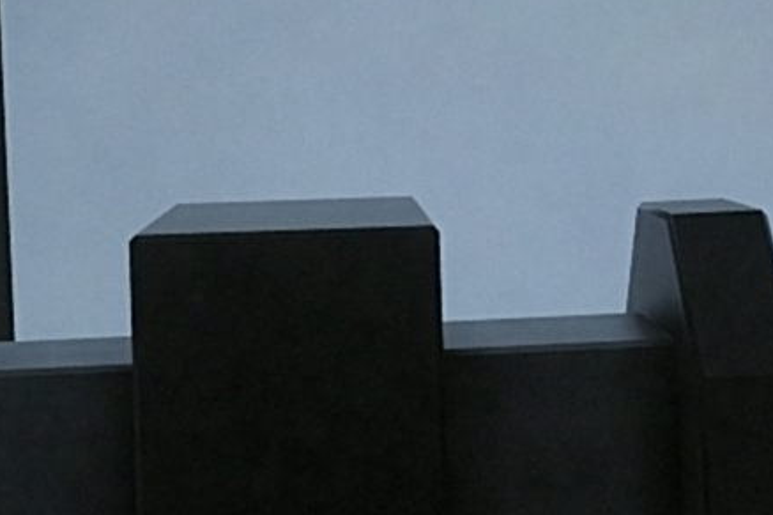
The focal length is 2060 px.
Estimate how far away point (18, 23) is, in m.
0.238
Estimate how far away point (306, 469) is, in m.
0.092
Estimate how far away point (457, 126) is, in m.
0.269
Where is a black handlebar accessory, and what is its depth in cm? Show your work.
Pixel: (344, 427)
Endpoints: (134, 413), (445, 404)
Size in the image = √((445 − 134)² + (413 − 404)²) = 311 px
Actual size ≈ 1.4 cm
Depth = focal length × actual size / size in the image = 2060 × 1.4 / 311 = 9.3 cm
